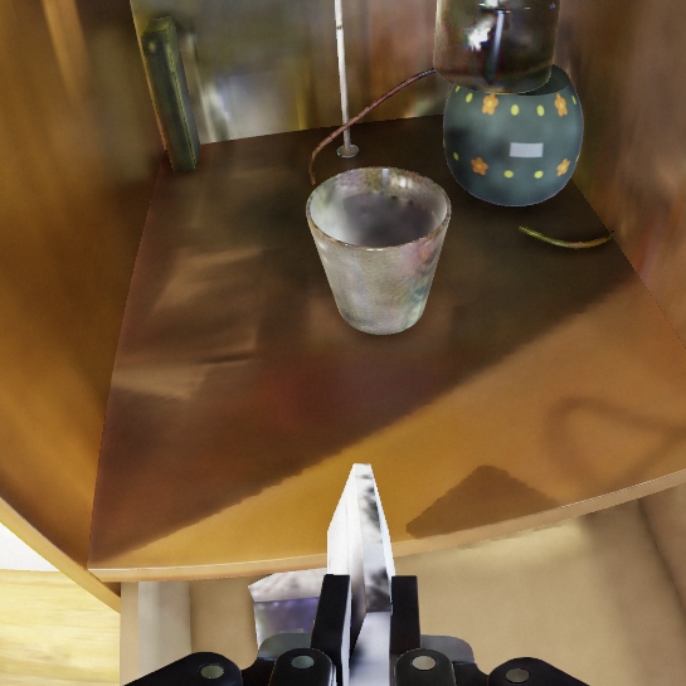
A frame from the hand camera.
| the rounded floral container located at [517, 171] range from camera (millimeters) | 364 |
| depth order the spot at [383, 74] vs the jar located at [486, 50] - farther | spot at [383, 74] |
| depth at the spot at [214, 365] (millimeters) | 336 |
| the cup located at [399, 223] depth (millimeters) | 339 |
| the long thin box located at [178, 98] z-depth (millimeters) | 423 |
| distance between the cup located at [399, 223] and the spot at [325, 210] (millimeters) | 47 |
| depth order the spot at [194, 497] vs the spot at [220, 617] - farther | spot at [220, 617] |
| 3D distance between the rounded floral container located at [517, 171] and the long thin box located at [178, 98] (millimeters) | 266 |
